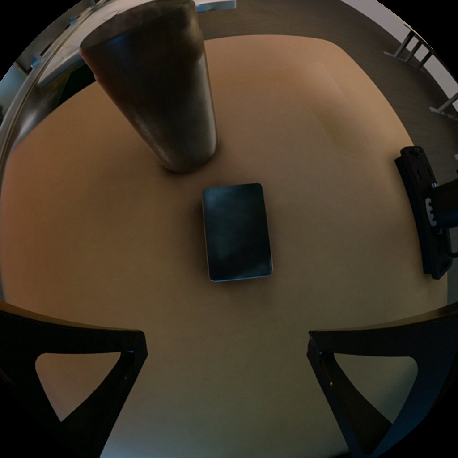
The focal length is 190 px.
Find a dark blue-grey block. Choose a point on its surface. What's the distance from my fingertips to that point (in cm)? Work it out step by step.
Where the fingertips would meet: pixel (226, 349), depth ≈ 7.1 cm
Dark blue-grey block: pixel (241, 250), depth ≈ 15.1 cm
Ahead = object depth - fingertip depth = 15.1 - 7.1 = 8.0 cm
Right of the fingertips ≈ 1.1 cm
Down from the fingertips ≈ -3.6 cm
Straight-line distance = √(ahead² + right² + down²) = √(8.0² + 1.1² + (-3.6)²) = 8.8 cm
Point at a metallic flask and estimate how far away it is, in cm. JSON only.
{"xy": [140, 44], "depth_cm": 4.8}
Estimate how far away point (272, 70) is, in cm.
21.6
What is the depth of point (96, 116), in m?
0.217
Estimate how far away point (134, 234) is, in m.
0.190
